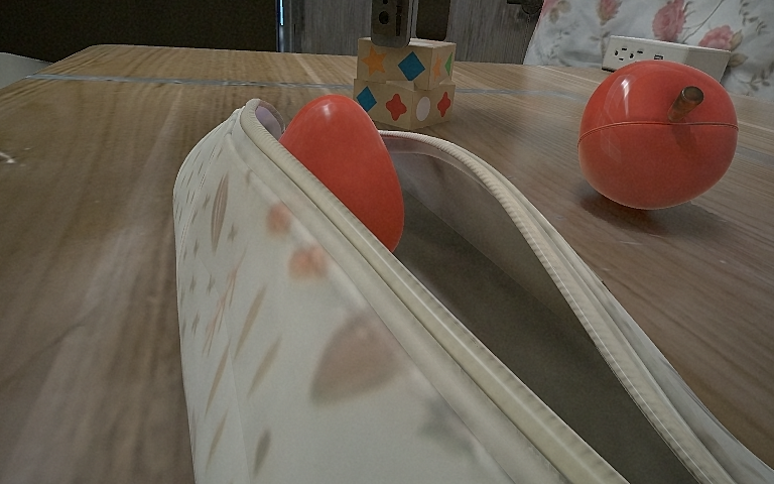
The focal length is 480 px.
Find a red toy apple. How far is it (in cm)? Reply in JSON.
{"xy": [653, 159], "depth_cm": 17.2}
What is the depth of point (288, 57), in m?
0.546
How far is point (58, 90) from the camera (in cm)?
31.6
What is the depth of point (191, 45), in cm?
160.7
